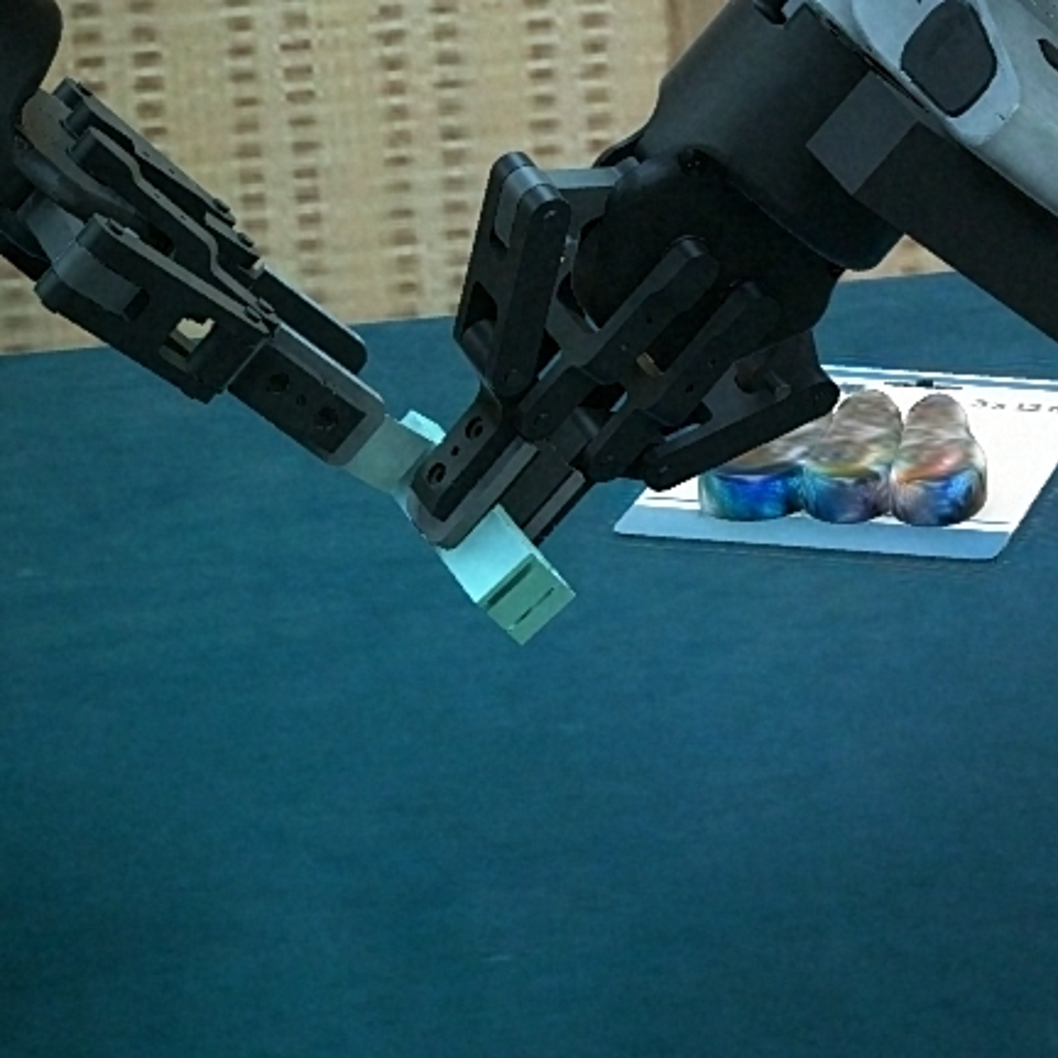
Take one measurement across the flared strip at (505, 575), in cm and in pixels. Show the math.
True size ≈ 3.1 cm
Edges: (470, 533), (545, 622)
Size in the image = √((545 - 470)² + (622 - 533)²) = 116 px
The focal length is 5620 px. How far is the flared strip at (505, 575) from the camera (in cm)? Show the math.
Distance from the camera = focal length × true size / size in the image = 5620 × 3.1 / 116 = 150.2 cm
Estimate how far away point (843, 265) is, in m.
1.46
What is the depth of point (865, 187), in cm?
139.1
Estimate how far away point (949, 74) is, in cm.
140.5
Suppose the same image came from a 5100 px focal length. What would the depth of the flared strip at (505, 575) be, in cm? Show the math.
Distance from the camera = focal length × true size / size in the image = 5100 × 3.1 / 116 = 136.3 cm
